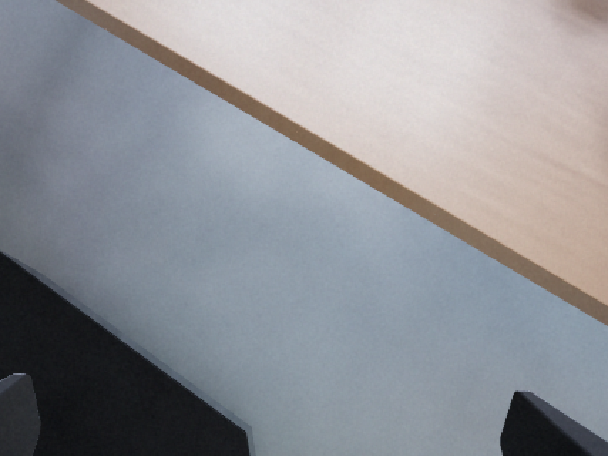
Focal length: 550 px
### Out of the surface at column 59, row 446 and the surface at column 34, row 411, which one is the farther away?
The surface at column 59, row 446

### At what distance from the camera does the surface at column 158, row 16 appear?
0.358 m

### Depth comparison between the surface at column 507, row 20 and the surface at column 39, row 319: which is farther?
The surface at column 39, row 319

